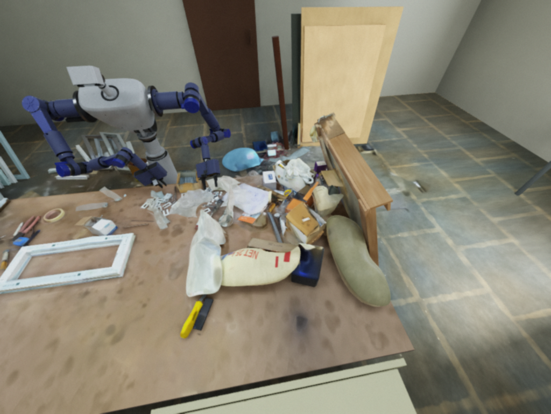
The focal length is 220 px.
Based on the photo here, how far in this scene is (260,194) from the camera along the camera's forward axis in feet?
4.698

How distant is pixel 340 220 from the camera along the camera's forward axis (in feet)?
3.604

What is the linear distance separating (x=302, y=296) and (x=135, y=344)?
0.726m

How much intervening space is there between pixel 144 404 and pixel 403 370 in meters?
1.513

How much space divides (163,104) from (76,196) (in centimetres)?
89.0

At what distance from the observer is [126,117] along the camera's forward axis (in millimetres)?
1261

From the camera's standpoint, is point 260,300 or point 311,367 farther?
point 260,300

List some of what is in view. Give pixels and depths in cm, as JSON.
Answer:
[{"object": "translucent plastic bag", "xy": [190, 202], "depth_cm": 141.3}, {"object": "olive green bag", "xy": [346, 239], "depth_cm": 103.8}]

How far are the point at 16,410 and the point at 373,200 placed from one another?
148.2cm

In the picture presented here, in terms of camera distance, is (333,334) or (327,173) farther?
(327,173)

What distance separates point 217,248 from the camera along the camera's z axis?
105.1 cm

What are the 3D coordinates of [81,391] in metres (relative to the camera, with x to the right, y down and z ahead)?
(-0.709, 0.671, 0.806)

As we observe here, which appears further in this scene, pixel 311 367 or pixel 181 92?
pixel 181 92

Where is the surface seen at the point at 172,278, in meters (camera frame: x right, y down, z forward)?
(-0.508, 0.354, 1.088)

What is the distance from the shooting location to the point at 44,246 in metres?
1.171

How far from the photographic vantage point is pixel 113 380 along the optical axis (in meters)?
0.826

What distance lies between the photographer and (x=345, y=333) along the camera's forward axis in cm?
92.4

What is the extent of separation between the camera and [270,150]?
10.082ft
